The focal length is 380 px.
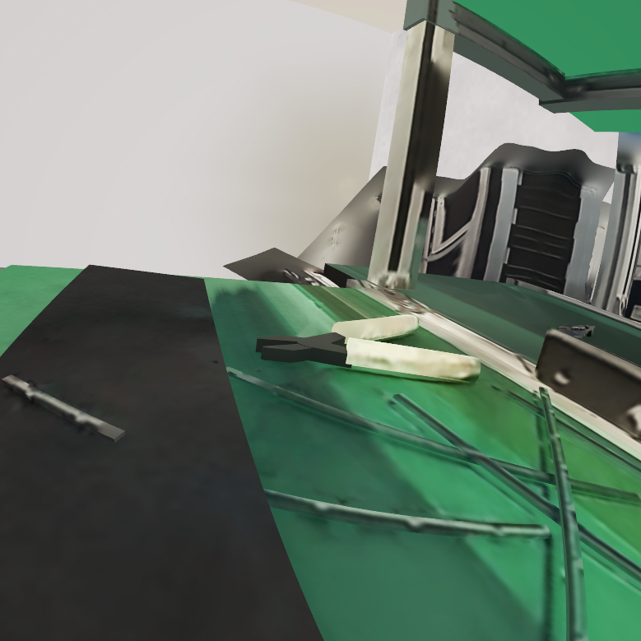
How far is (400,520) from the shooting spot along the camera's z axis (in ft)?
0.279

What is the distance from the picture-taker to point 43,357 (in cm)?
12.1

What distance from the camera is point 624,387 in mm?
144

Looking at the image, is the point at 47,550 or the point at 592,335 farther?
the point at 592,335

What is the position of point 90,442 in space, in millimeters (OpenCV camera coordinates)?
(-61, 33, 86)

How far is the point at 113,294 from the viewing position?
0.211 m

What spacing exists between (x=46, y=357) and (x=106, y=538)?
0.094 m

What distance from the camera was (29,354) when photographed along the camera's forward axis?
12.1cm

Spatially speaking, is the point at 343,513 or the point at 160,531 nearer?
the point at 160,531

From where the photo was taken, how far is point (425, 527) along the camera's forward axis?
83 mm

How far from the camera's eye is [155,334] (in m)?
0.164

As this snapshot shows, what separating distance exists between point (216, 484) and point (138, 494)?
0.062 ft

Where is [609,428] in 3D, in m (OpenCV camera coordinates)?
(0.137, 0.053, 0.141)

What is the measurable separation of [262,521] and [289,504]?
0.014 meters

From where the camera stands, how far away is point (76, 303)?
18.6 cm

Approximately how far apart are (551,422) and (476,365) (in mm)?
49

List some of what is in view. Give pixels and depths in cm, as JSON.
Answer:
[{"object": "metal rail", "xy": [578, 380], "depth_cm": 17.1}]

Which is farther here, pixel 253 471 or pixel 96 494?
pixel 253 471
